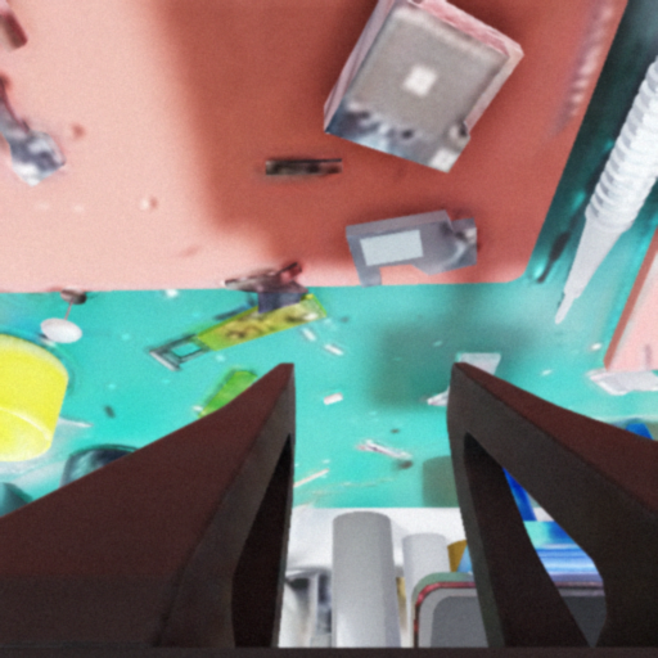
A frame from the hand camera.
depth of the grey cylinder at pixel x=370, y=594: 277 mm
depth of the small dark component at pixel x=279, y=280: 155 mm
depth of the surface at x=310, y=480: 267 mm
depth of the surface at x=378, y=152: 125 mm
depth of the surface at x=13, y=138: 119 mm
depth of the surface at x=654, y=453: 61 mm
sensor-to-surface at x=271, y=513 distance: 95 mm
